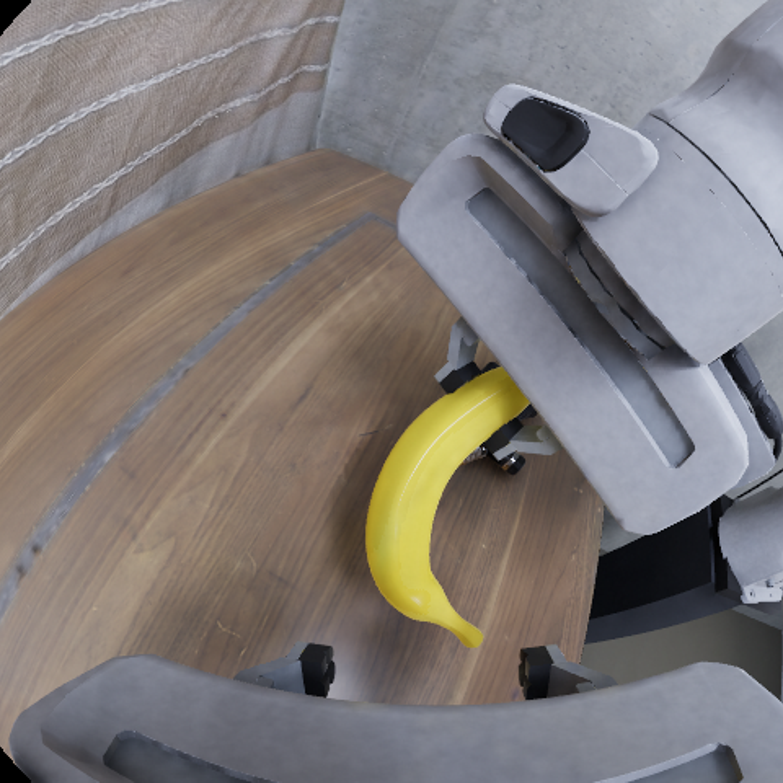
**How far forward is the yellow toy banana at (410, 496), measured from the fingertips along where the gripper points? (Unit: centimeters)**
Roughly 4.6 centimeters ahead of the tips.

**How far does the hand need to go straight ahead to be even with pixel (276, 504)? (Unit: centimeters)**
That'd be 15.5 centimeters.

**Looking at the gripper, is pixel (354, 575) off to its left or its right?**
Pixel (354, 575)? left.

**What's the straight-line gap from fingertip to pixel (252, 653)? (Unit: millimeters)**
Approximately 171 millimeters.

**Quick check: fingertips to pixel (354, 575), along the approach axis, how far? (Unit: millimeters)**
That'd be 152 millimeters.

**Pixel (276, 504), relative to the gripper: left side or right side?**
Left for pixel (276, 504).

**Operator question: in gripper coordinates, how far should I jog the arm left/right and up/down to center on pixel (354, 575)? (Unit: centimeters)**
In the tool frame, pointing the fingers straight at pixel (354, 575) calls for a shift of 6.1 centimeters to the left and 1.7 centimeters down.

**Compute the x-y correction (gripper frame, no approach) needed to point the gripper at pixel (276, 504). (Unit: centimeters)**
It's 12.7 centimeters to the left and 3.6 centimeters up.

